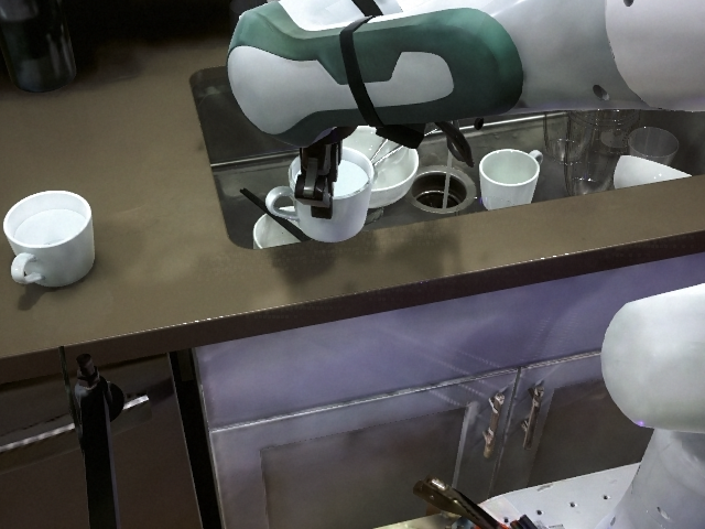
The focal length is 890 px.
The camera's distance to the white mug at (36, 234) is greater than its distance to the point at (579, 66) by 51.3 centimetres.
Comparing the point at (217, 25) and the point at (375, 245), the more distant object is the point at (217, 25).
In the real scene, the dark tumbler at (35, 38) and the white mug at (36, 234) are separated by 34.8 centimetres, point to point.
The direct distance between the point at (375, 245) and the point at (474, 368) works out to 23.7 centimetres.
In camera coordinates, the dark tumbler at (35, 38) has a depth of 116.8 centimetres.
